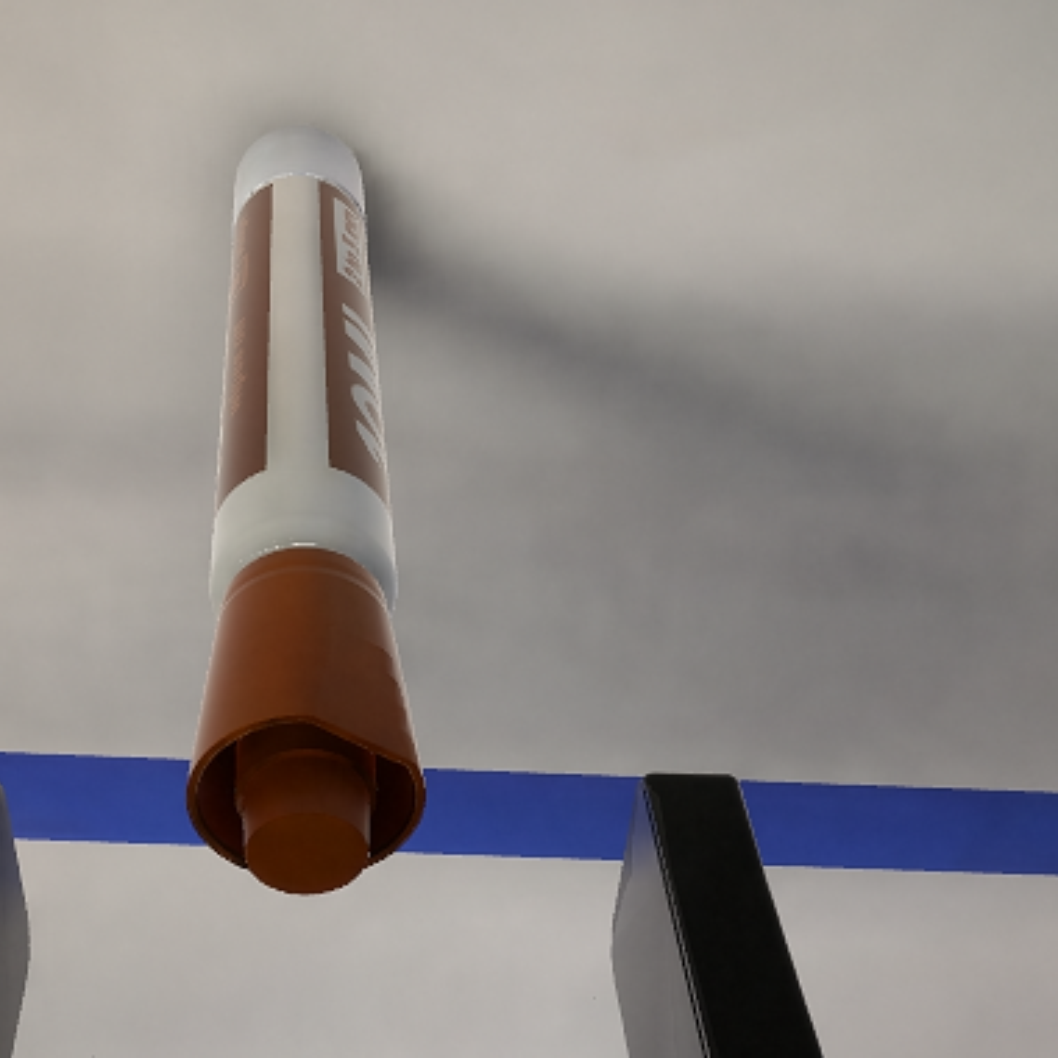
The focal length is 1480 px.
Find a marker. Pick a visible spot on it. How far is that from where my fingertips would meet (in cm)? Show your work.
Where the fingertips would meet: pixel (319, 833), depth ≈ 11.6 cm
Marker: pixel (302, 471), depth ≈ 13.6 cm
Ahead = object depth - fingertip depth = 13.6 - 11.6 = 2.0 cm
Right of the fingertips ≈ -0.2 cm
Down from the fingertips ≈ -2.9 cm
Straight-line distance = sqrt(ahead^2 + right^2 + down^2) = sqrt(2.0^2 + (-0.2)^2 + (-2.9)^2) = 3.5 cm
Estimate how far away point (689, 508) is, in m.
0.243
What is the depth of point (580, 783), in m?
0.281
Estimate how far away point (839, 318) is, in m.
0.223
